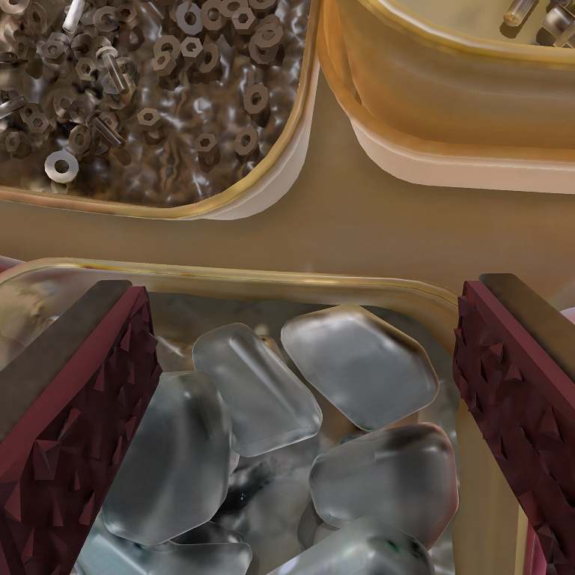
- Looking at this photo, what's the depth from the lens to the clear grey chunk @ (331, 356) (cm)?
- Roughly 12.7 centimetres from the viewpoint.
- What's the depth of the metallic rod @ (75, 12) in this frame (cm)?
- 17.8 centimetres from the camera.
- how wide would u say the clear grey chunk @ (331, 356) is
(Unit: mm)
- 26 millimetres wide.
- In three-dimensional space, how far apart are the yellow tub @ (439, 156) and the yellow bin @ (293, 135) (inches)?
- Approximately 1.5 inches.
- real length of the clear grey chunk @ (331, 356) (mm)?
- 38 millimetres, roughly.
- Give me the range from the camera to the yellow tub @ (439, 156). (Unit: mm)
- It's about 124 millimetres away.
